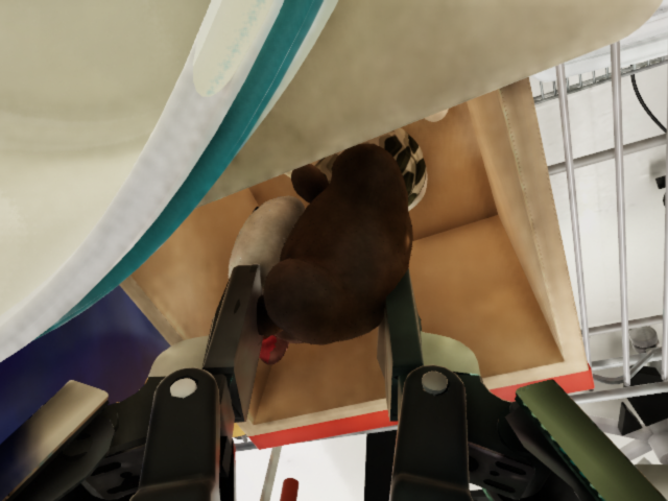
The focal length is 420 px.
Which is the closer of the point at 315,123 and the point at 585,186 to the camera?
the point at 315,123

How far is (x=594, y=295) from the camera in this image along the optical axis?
3.510 feet

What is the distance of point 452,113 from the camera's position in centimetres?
16.9

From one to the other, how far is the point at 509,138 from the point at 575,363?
69mm

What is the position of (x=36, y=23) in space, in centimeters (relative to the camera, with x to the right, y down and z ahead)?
(-4.9, -3.8, 7.2)

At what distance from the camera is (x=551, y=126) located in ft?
2.846

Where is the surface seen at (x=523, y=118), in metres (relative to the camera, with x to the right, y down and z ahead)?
(0.038, -0.026, 0.084)

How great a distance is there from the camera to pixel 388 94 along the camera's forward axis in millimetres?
72

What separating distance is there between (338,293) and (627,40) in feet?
1.930

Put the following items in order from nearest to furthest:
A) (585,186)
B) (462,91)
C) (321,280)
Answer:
(462,91), (321,280), (585,186)

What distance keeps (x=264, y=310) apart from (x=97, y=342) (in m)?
0.113

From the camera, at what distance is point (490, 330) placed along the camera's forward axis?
5.39 inches

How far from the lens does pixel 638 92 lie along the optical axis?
2.655 ft

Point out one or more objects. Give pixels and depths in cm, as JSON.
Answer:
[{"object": "brown plush toy", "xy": [336, 246], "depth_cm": 10.5}]

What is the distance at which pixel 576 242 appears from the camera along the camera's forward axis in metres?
0.203

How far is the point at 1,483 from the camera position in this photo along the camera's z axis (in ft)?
0.225

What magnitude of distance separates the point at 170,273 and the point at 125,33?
0.077 meters

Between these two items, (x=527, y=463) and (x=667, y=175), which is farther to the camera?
(x=667, y=175)
